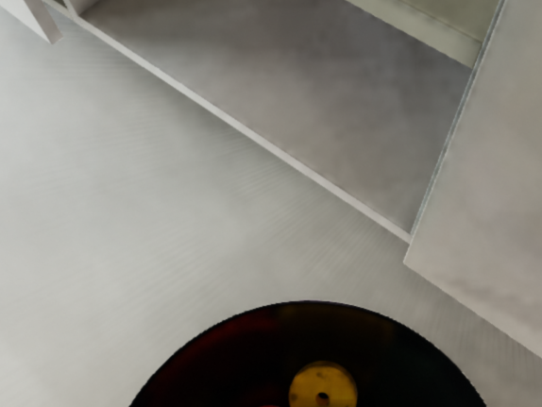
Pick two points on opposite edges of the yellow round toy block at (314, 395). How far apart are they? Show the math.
Actual size ≈ 3.6 cm
Edge pixels: (288, 395), (356, 395)
Apparent size = 356 - 288 = 68 px
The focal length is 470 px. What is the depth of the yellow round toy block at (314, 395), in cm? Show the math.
Depth = focal length · actual size / apparent size = 470 · 3.6 / 68 = 24.9 cm
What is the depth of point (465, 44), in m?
0.130
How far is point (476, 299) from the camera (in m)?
0.213
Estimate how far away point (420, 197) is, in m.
0.237
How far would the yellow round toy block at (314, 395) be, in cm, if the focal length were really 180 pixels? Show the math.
Depth = focal length · actual size / apparent size = 180 · 3.6 / 68 = 9.5 cm
